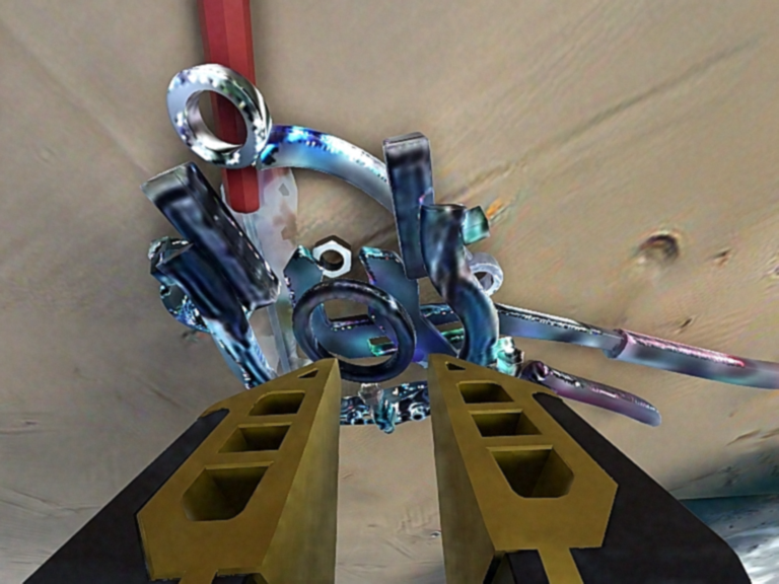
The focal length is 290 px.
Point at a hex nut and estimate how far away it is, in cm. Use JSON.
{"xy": [333, 243], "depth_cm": 10.7}
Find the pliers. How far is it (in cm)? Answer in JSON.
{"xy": [701, 365], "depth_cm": 13.1}
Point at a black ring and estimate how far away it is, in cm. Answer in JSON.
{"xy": [311, 347], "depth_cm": 11.4}
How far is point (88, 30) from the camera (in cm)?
7.7
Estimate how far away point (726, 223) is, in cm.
12.3
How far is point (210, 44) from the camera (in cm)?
7.1
